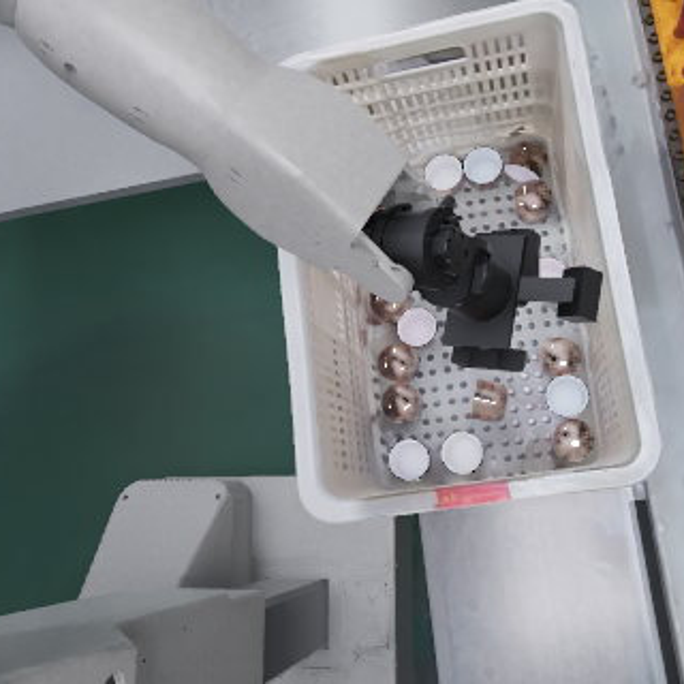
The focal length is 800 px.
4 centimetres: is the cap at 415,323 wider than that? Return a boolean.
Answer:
True
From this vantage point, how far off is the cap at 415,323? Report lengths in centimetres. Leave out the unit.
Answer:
112.9
